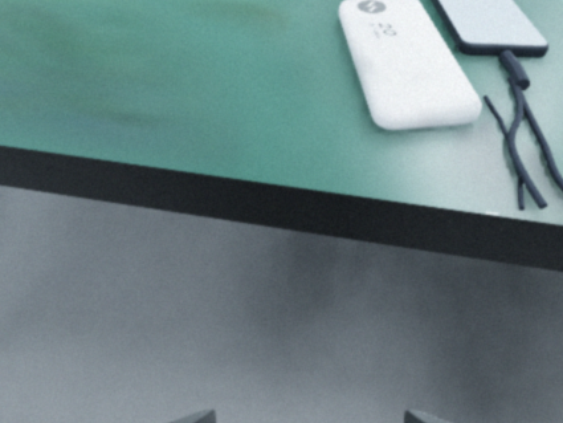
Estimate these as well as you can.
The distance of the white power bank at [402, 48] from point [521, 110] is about 9.2 centimetres.
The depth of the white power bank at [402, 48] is 29.7 centimetres.
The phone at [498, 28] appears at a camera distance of 32.4 centimetres.
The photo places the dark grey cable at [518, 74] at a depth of 28.2 centimetres.
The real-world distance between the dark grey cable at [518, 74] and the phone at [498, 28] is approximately 6.6 centimetres.
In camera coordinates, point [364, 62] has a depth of 28.8 centimetres.
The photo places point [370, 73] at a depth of 27.9 centimetres.
